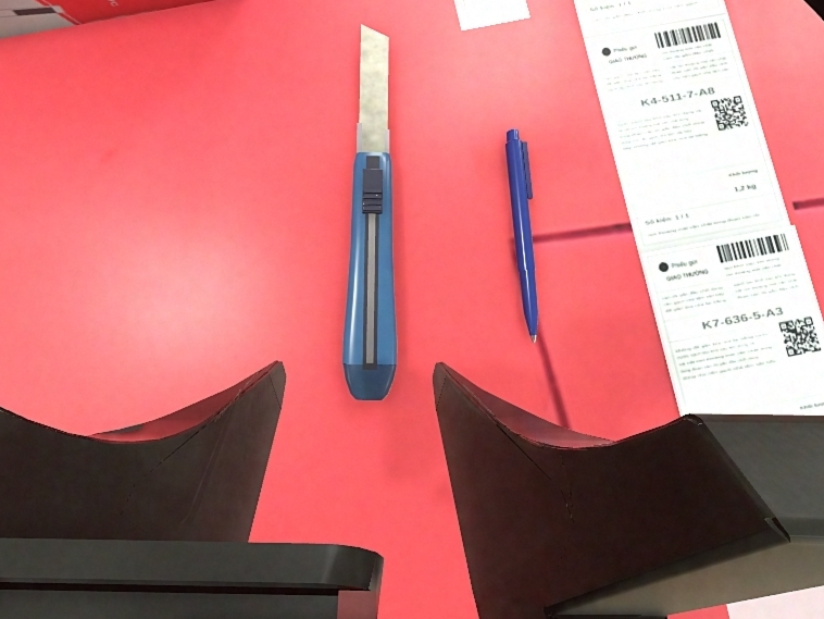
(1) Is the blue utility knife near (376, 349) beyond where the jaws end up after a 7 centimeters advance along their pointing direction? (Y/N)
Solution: N.
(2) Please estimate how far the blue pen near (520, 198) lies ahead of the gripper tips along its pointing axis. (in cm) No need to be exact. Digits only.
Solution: 12
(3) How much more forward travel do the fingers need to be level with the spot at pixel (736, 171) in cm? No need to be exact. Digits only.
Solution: 15
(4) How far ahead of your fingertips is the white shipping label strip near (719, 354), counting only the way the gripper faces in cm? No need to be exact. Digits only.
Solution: 6
